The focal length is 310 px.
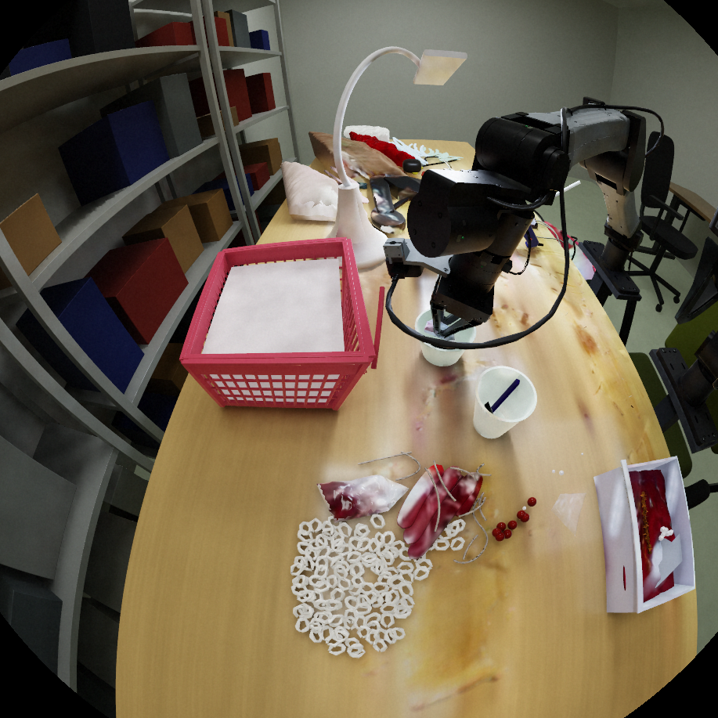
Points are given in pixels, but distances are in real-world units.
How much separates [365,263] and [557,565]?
574 mm

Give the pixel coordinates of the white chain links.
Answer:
[377,563]

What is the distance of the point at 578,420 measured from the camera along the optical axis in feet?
1.170

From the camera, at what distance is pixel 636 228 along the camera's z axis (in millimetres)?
415

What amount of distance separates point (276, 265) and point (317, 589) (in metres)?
0.436

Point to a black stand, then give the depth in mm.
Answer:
(387, 221), 664 mm

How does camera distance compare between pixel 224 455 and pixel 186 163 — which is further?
pixel 186 163

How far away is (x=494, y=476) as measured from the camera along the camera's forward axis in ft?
1.081

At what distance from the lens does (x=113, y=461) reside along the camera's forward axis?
593 millimetres

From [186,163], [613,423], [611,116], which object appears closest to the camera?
[611,116]

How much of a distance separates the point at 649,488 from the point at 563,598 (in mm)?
165

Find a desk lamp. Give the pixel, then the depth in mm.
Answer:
[428, 65], 410 mm

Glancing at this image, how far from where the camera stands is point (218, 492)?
340 millimetres

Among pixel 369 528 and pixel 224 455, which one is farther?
pixel 224 455

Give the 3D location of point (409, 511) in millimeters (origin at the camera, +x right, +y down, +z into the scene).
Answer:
(52, 161, 301)

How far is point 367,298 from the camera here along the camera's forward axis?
53.9 centimetres

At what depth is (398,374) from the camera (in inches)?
17.09

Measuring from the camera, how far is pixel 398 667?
8.05 inches

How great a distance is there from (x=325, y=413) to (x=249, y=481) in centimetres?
13.3

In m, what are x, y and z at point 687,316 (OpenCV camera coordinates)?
(0.290, -0.032, 0.165)
